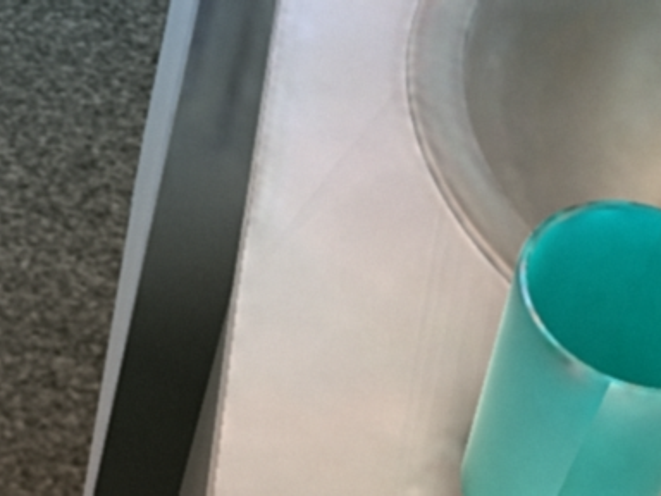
viewer distance to the point at (551, 359) (m) = 0.374
viewer distance to the point at (80, 161) (m) = 1.137
viewer distance to the point at (133, 116) (m) = 1.163
viewer distance to the point at (551, 314) (m) = 0.411
viewer distance to the point at (14, 421) (m) = 1.030
